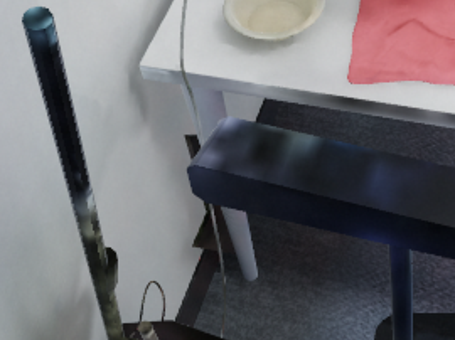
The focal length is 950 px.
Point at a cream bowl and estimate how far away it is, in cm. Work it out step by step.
Pixel: (273, 10)
Opposite edges: (224, 5), (325, 5)
Size in the image = 325 - 224 = 101 px
Real size ≈ 16.0 cm
Depth = focal length · real size / size in the image = 950 · 16.0 / 101 = 150.5 cm
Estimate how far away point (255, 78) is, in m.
1.450
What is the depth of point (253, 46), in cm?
149.2
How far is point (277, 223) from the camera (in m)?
2.183
